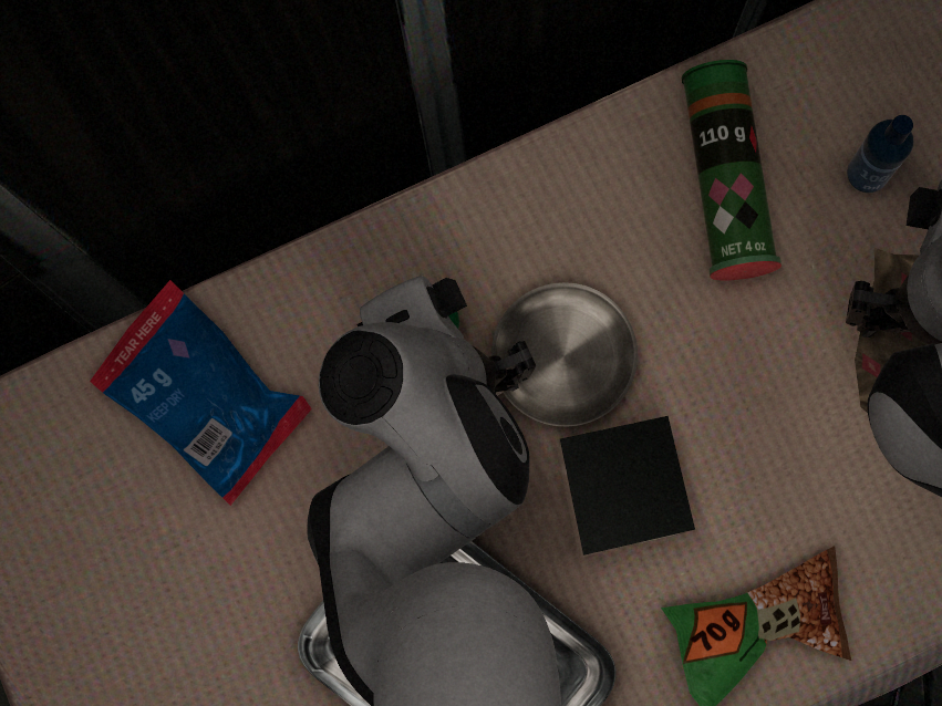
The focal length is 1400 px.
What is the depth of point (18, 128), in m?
1.296
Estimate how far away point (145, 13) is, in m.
1.214
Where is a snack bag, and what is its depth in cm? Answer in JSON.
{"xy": [724, 626], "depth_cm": 129.9}
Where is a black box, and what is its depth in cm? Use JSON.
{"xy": [606, 484], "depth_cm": 127.6}
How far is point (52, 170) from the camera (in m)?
1.413
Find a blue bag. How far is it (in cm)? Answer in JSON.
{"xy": [169, 375], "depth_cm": 135.1}
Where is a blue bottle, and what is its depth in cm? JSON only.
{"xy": [888, 157], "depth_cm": 130.4}
